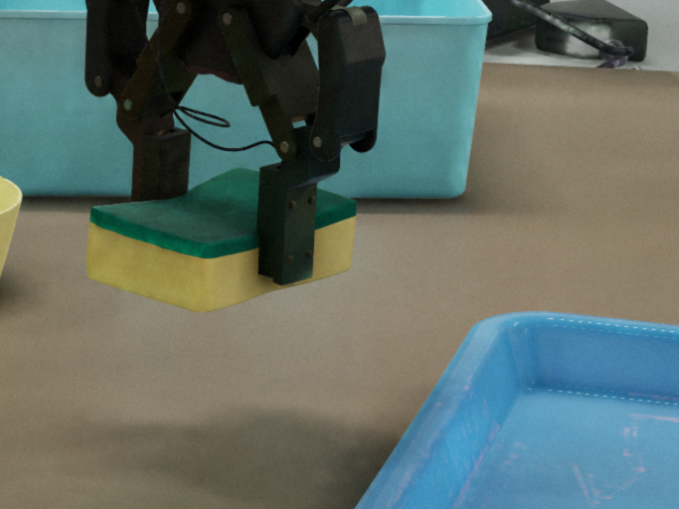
**Range to the point at (671, 136)?**
6.2 ft

**Need depth of the point at (227, 103) from the camera.**
5.6 ft

**I want to know how far the point at (670, 106) is from the camera.**
6.5 ft

**The point at (56, 506) vs the point at (37, 319): is the first one farther from the camera? (yes/no)**
No

**For this photo, is the point at (67, 14) or the point at (168, 398) closer to the camera?**
The point at (168, 398)

